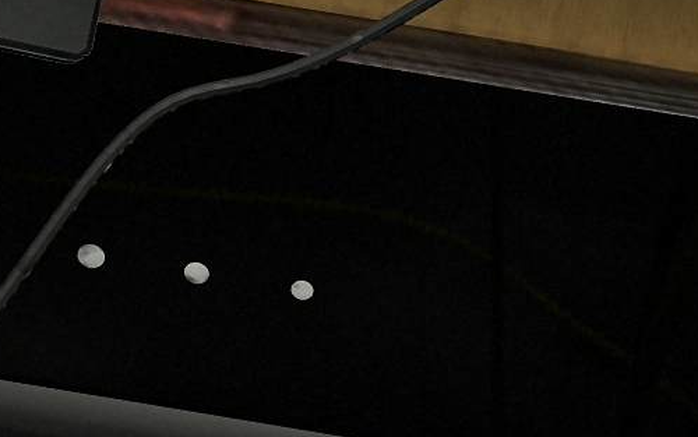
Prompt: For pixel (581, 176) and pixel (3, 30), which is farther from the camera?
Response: Pixel (581, 176), by depth.

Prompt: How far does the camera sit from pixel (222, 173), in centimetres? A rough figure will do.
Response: Roughly 79 centimeters.

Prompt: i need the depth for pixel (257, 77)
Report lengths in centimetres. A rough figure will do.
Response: It's 71 centimeters away.

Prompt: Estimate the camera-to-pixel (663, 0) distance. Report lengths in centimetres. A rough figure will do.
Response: I'd estimate 78 centimeters.

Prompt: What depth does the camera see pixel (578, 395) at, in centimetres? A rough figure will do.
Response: 82 centimeters or so.

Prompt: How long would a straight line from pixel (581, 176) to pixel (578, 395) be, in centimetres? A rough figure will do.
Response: Straight line: 7 centimeters.

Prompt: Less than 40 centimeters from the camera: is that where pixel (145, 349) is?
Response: Nope.

